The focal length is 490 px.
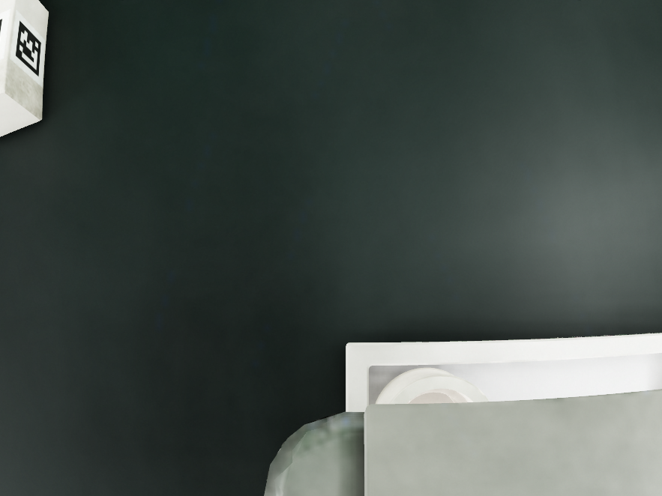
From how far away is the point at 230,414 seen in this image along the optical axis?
0.16 metres

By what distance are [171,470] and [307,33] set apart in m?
0.17

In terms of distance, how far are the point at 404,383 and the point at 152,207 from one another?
11.0cm

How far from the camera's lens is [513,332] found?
163 mm

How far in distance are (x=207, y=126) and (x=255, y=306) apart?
7.1 centimetres

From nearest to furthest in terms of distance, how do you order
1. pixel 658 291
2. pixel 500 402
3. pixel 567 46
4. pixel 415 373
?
1. pixel 500 402
2. pixel 415 373
3. pixel 658 291
4. pixel 567 46

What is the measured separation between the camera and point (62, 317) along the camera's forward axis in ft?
0.55

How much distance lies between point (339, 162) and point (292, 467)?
12.9 centimetres

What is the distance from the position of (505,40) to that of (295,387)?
6.28 inches

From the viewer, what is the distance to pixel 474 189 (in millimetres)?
173

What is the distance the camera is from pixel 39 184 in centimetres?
17.9

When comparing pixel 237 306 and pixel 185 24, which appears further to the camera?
pixel 185 24

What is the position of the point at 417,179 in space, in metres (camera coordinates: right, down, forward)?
(0.031, -0.025, 0.174)

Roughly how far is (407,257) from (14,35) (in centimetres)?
18.2

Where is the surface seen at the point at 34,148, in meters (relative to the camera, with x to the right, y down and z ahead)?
(-0.126, -0.043, 0.182)

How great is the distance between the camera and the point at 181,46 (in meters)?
0.19

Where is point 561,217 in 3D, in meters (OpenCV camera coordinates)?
(0.086, -0.012, 0.170)

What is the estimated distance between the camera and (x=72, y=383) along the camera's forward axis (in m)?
0.16

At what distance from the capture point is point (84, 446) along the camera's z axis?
0.524 ft

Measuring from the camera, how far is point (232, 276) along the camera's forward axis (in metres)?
0.17

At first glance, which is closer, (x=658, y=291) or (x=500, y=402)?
(x=500, y=402)

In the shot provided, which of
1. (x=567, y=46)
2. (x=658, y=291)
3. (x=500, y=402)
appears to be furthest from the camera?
(x=567, y=46)
